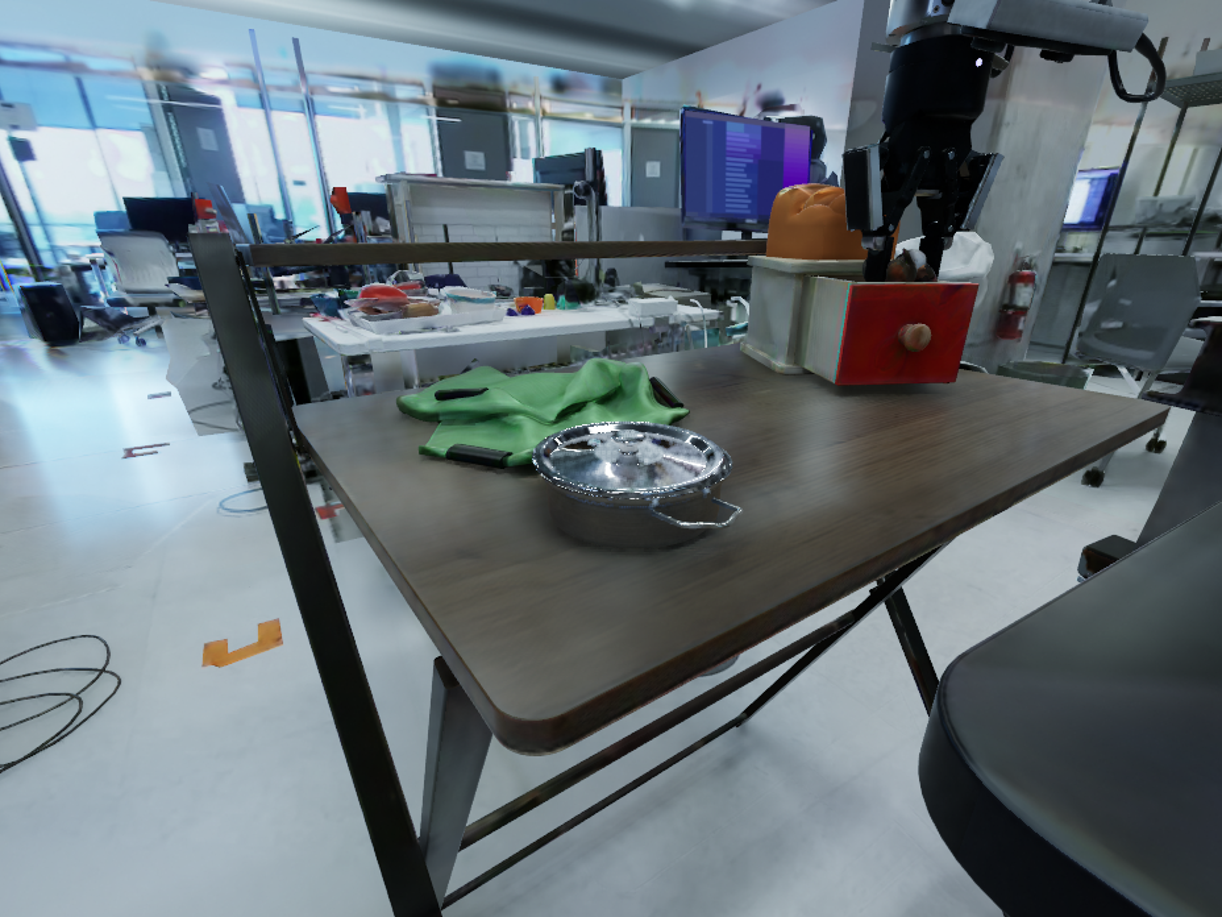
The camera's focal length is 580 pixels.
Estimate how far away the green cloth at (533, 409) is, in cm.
47.3
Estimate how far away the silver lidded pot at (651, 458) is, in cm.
29.0
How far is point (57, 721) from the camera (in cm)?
109.4
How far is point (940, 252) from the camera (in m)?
0.515
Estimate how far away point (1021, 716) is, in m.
0.092
